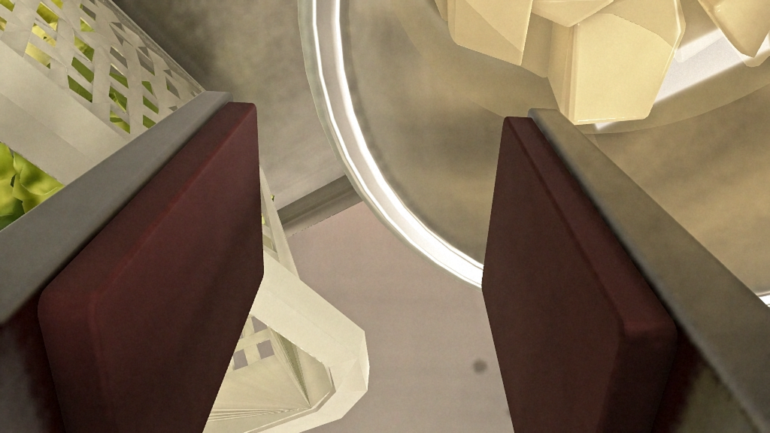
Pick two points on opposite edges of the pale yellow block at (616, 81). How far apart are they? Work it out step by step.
True size ≈ 3.2 cm
Edges: (612, 121), (624, 19)
Size in pixels = √((624 - 612)² + (121 - 19)²) = 103 px
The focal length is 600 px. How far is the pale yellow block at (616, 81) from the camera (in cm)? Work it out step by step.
Depth = focal length · true size / size in pixels = 600 · 3.2 / 103 = 18.6 cm
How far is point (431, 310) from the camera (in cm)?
48.1
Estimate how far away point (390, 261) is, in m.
0.524
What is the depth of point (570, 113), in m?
0.189
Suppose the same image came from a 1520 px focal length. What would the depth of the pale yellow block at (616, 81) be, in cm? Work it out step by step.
Depth = focal length · true size / size in pixels = 1520 · 3.2 / 103 = 47.2 cm
